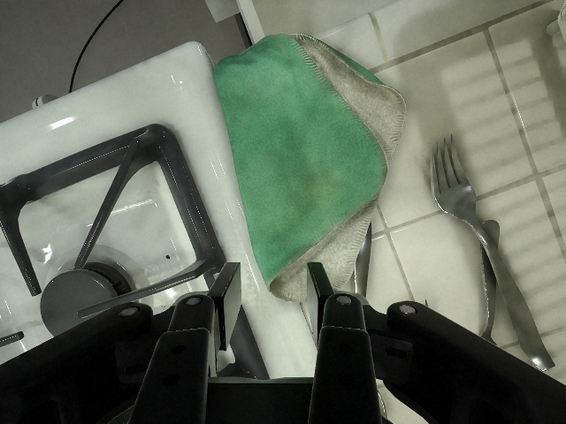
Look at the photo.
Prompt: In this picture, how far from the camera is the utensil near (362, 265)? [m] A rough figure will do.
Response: ~0.20 metres

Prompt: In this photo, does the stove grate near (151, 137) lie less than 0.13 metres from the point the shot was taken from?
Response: no

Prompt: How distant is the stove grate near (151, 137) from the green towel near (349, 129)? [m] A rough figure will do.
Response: ~0.14 metres

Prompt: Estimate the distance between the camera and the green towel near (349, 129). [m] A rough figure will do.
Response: ~0.19 metres

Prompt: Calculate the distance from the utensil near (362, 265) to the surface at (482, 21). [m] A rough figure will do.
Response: ~0.19 metres

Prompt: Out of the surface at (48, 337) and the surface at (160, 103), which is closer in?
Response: the surface at (160, 103)

